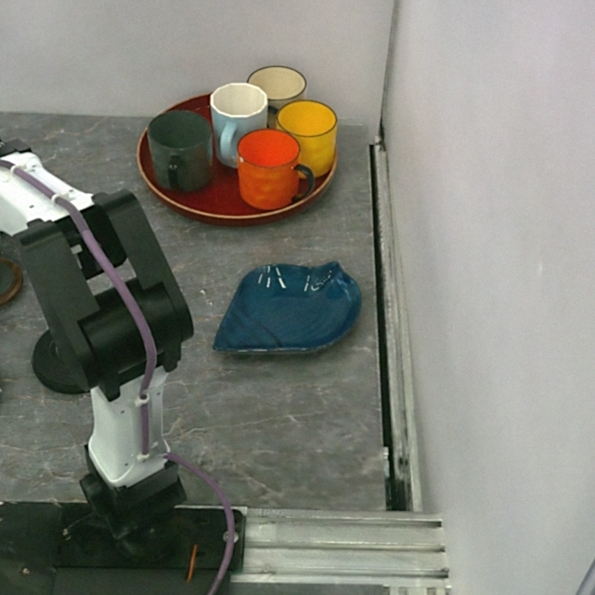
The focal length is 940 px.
Operator: For this image, determine the depth of the dark green mug near (185, 166). Use mm.
Robot: 1342
Operator: From this vantage point, how far off is the light blue mug near (232, 103) in mm?
Robot: 1407
Operator: Please tell me the depth of the orange mug near (269, 162) as seen from the camera. Use mm.
Robot: 1398
Operator: Can you measure the orange mug near (269, 162) to the light blue mug near (232, 103) in mm?
Robot: 104
Operator: Tell me whether point (82, 493) is closer to the camera than point (137, 208). True or false?
Robot: False
